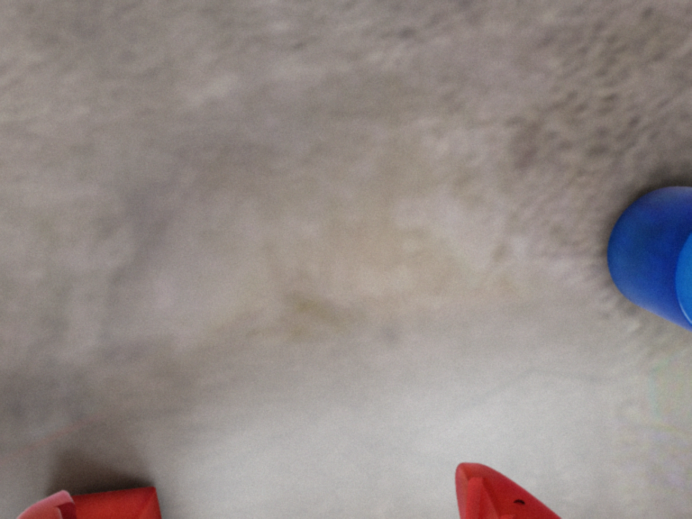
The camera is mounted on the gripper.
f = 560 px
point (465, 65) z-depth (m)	0.153
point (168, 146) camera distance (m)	0.157
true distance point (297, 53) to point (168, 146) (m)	0.044
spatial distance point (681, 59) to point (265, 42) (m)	0.114
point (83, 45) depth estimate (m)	0.152
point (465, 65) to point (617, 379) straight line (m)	0.103
